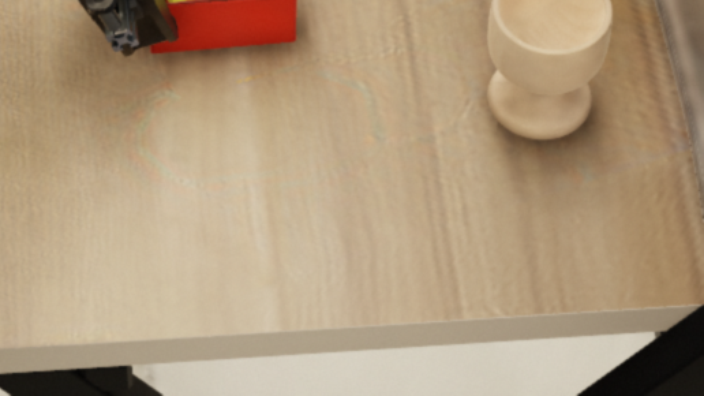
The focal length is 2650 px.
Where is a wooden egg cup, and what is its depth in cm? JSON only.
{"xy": [538, 81], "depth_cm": 103.2}
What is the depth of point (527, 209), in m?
1.045
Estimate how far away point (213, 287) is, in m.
1.020
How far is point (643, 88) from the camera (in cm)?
108.4
